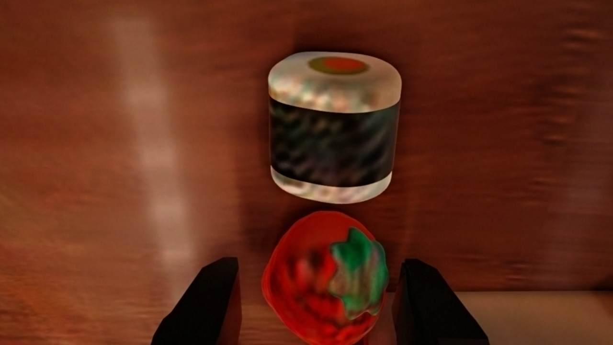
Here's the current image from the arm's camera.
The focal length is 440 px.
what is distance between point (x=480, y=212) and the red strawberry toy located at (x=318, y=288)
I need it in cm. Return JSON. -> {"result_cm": 7.1}
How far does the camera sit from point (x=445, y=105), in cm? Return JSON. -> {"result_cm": 14.1}
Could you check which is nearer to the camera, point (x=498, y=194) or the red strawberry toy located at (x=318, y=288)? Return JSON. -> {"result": "red strawberry toy located at (x=318, y=288)"}
